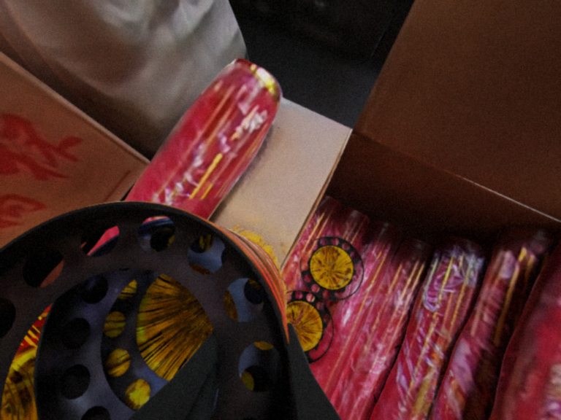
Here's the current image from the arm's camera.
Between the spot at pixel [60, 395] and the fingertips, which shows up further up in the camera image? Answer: the fingertips
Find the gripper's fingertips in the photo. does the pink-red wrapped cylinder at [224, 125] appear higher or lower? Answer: higher
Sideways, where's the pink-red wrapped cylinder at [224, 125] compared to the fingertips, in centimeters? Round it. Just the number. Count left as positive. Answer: +6
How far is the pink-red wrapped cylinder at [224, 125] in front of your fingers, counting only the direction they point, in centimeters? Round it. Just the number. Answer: 21
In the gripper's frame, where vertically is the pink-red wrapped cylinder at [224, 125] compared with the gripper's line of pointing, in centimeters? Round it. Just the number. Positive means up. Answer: +12
